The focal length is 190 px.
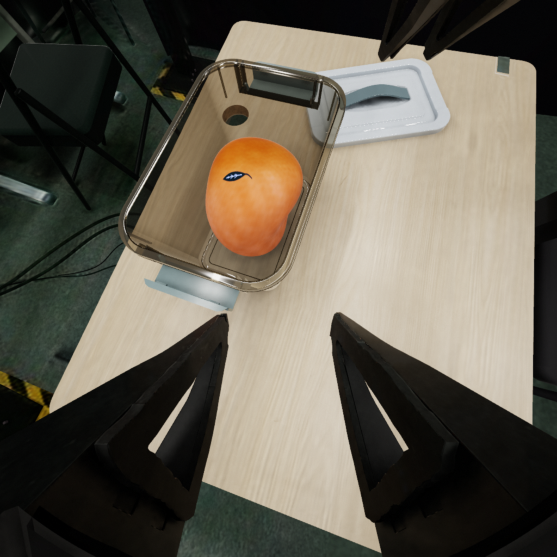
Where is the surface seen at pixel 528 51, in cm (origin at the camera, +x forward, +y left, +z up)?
(84.0, -110.6, 100.1)

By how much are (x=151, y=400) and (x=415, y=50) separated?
0.651 meters

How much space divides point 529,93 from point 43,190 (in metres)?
1.896

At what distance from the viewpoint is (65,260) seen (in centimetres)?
95.3

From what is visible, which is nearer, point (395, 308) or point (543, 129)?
point (395, 308)

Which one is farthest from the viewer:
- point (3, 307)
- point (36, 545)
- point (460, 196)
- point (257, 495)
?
point (3, 307)

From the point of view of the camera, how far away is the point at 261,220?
0.187 m

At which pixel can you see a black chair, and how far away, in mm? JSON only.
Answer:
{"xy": [53, 94], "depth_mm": 600}

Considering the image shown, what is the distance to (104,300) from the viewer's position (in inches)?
11.29

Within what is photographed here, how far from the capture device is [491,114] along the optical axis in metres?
0.333

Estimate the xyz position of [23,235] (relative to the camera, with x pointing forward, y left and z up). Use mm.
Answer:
(995, 1337, 226)

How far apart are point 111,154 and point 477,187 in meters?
1.601

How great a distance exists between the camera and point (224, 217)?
0.621 ft

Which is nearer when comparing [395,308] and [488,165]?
[395,308]

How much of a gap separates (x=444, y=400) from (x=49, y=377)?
53.76 inches

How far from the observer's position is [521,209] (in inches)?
11.47

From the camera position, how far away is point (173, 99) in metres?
1.164

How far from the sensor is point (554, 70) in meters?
0.873
